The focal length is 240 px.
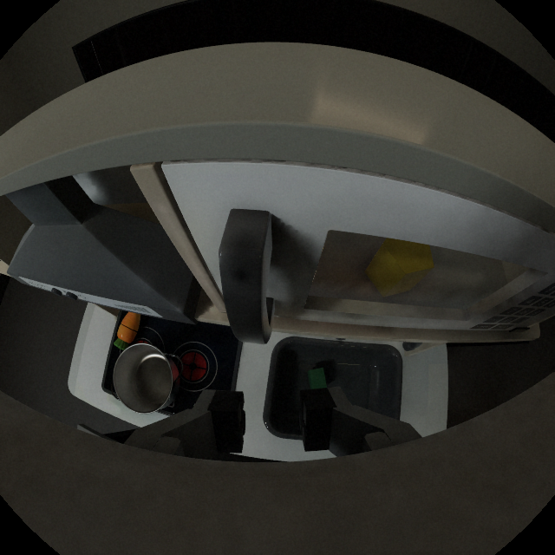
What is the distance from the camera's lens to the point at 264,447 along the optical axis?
0.33 meters

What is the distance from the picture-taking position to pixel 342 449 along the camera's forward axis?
2.37 inches

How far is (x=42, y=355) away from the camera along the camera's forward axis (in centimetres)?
87.5

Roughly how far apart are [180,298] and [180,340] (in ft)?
1.00

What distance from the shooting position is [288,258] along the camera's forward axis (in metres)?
0.09

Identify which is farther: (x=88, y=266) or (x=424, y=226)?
(x=88, y=266)

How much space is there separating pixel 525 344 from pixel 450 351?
26.95 inches

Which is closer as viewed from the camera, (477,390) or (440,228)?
(440,228)

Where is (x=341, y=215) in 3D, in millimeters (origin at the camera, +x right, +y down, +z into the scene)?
(18, -18, 66)

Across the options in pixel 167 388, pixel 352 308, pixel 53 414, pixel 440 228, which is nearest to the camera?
pixel 440 228

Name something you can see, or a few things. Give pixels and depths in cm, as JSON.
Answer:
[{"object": "carrot", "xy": [133, 320], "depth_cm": 39.7}, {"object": "silver pot", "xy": [155, 388], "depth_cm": 37.0}]

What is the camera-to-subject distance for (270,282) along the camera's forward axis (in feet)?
0.37

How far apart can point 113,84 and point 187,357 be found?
41.0 centimetres

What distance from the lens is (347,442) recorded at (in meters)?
0.06

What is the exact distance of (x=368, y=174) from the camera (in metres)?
0.05

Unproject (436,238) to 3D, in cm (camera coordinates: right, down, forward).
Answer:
(5.2, -1.3, 6.7)

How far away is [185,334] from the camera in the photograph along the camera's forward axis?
0.42 m

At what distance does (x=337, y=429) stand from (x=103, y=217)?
192 mm
